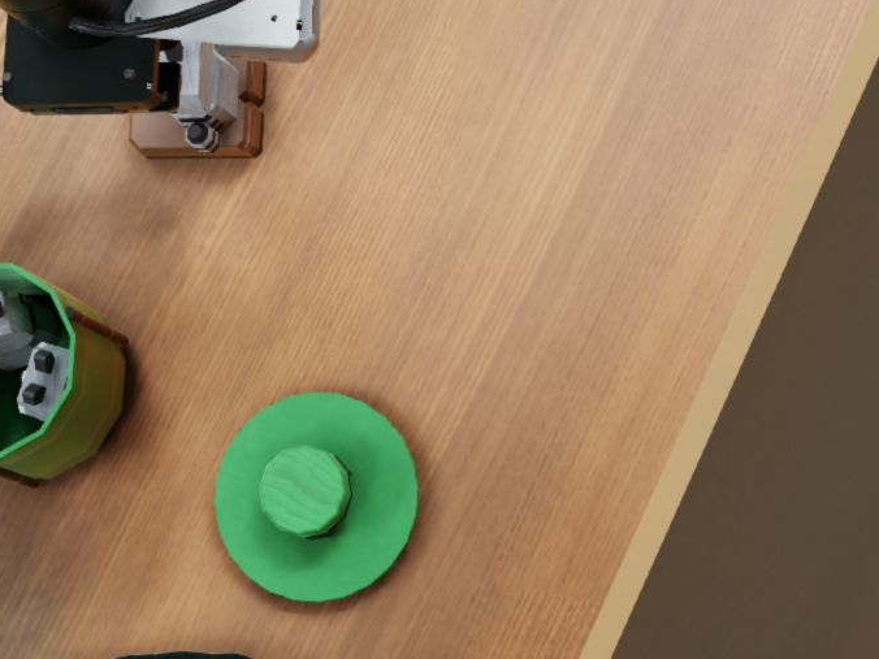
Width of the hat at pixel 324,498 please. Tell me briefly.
In reality, the hat at pixel 324,498 is 0.09 meters wide.
